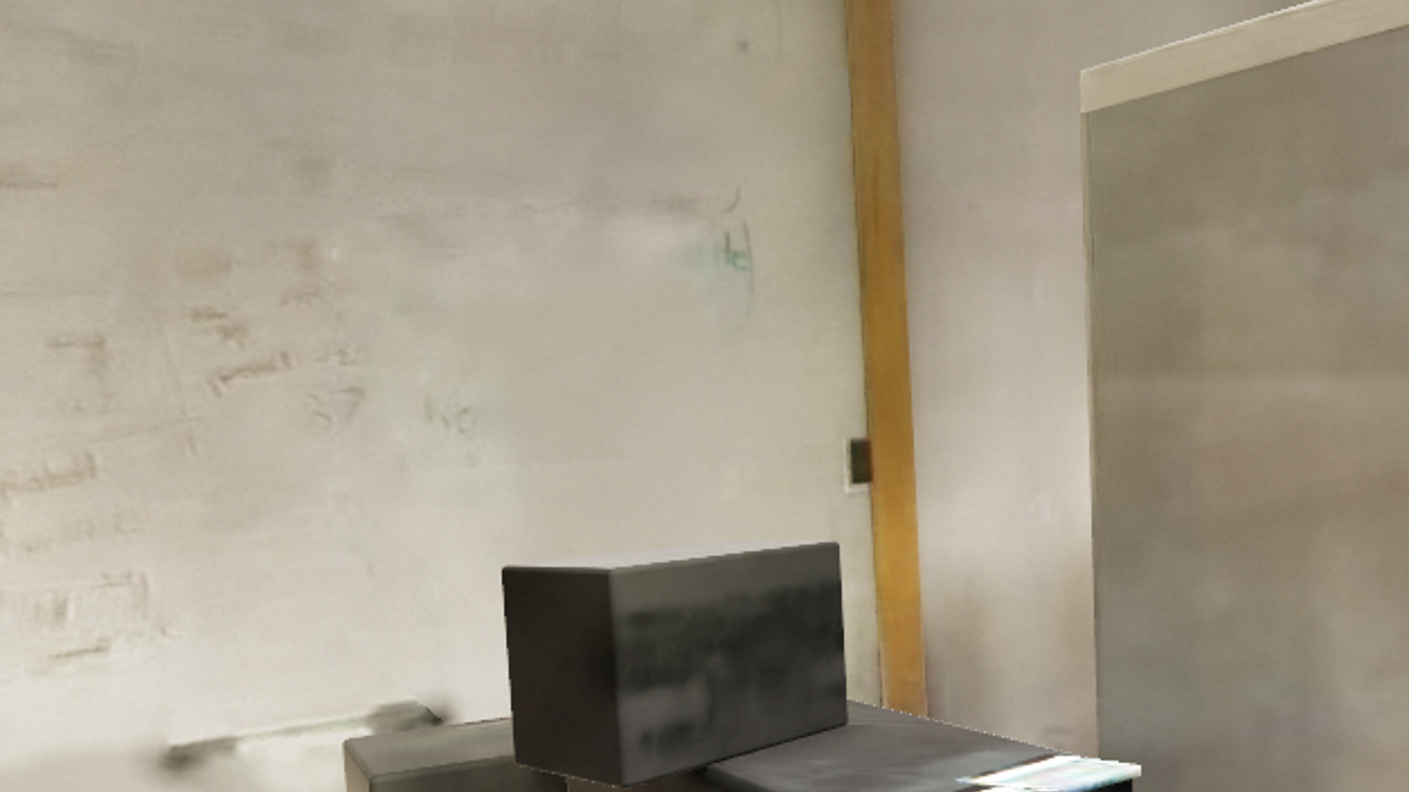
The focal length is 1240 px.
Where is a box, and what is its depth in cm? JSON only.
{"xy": [649, 685], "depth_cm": 69.0}
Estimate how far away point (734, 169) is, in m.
1.27
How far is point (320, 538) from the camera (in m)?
1.21
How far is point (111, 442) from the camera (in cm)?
116.0
